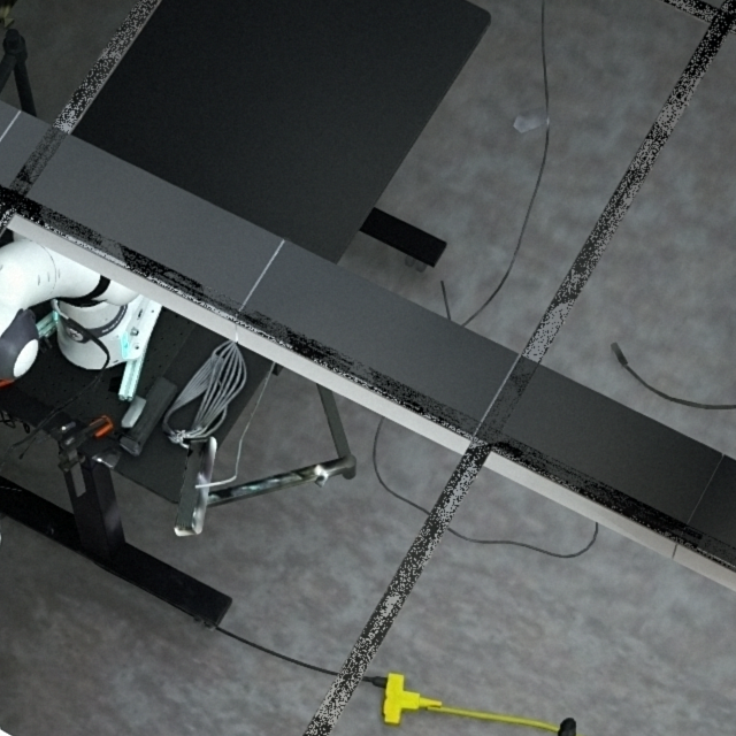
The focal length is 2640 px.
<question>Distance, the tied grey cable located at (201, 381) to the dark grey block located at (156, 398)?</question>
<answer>0.10 m</answer>
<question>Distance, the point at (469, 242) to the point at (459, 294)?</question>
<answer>0.14 m</answer>
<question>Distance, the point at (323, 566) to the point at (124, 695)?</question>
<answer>0.51 m</answer>
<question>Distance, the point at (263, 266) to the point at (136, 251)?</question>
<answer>0.15 m</answer>
